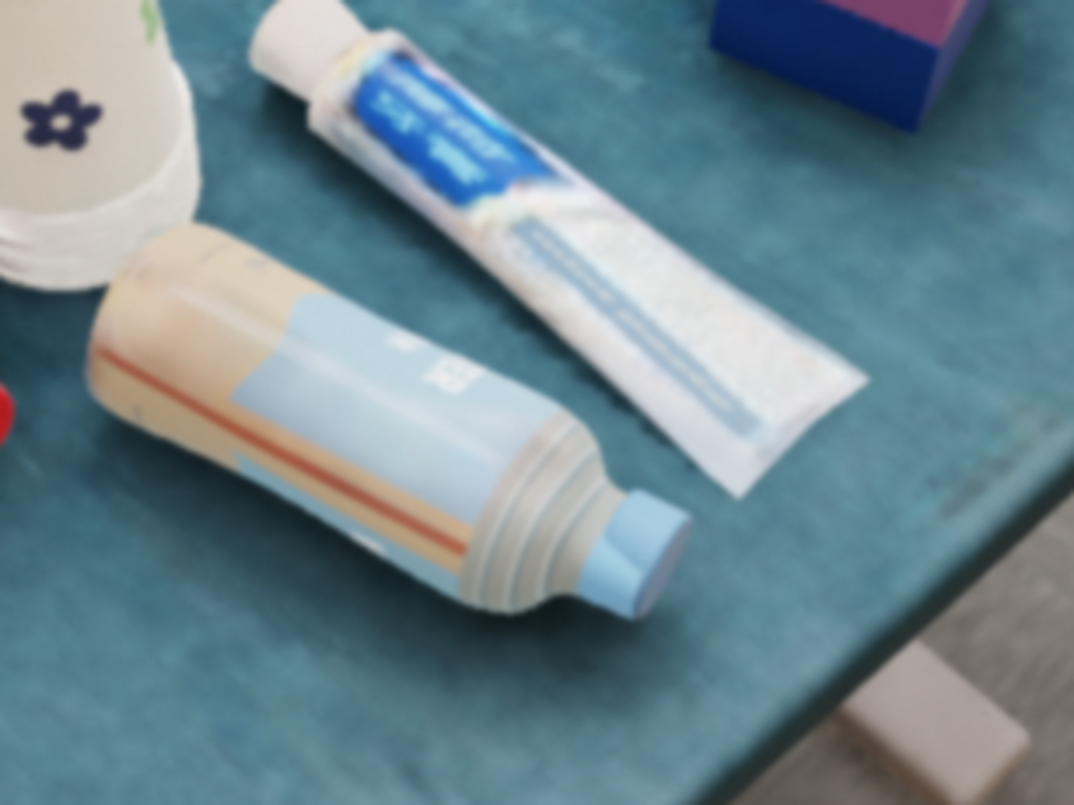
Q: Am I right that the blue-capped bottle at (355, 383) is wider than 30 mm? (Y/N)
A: Y
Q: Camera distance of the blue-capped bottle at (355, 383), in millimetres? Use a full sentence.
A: The blue-capped bottle at (355, 383) appears at a camera distance of 615 mm.
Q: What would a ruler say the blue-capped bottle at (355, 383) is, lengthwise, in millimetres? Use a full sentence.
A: The longest side of the blue-capped bottle at (355, 383) is approximately 153 mm.
